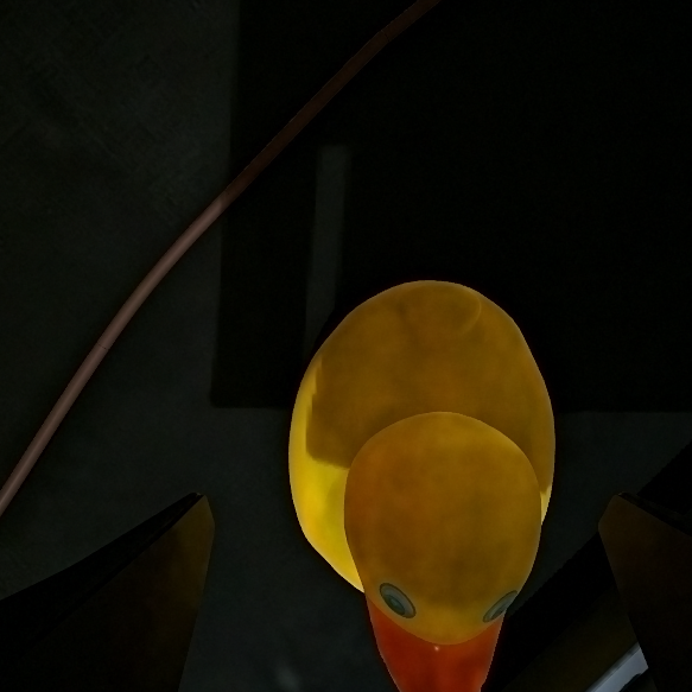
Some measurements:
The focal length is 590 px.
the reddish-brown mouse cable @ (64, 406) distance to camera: 5.8 in
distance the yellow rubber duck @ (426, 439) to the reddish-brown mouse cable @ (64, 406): 3.8 in
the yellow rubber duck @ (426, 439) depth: 3.7 in
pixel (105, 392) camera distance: 6.0 in
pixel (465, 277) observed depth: 5.9 in
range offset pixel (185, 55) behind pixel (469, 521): 2.5 in
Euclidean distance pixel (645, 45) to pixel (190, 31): 4.4 in
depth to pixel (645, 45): 5.8 in
